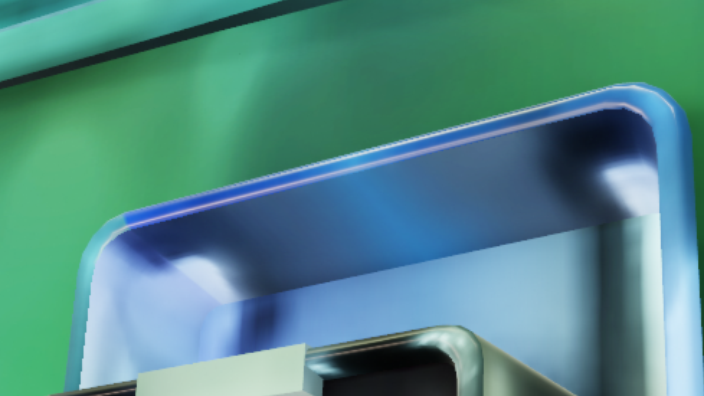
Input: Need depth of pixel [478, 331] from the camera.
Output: About 67.8 centimeters from the camera.
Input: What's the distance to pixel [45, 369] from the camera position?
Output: Depth: 81.8 centimeters.
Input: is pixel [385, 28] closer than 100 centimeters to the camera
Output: yes
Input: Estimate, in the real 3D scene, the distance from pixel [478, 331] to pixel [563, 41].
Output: 13.2 centimeters or so.
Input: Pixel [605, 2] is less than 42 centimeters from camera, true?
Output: no
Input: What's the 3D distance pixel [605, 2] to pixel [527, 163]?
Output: Roughly 10.2 centimeters in a straight line.
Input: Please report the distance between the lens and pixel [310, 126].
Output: Estimated at 77.8 centimeters.
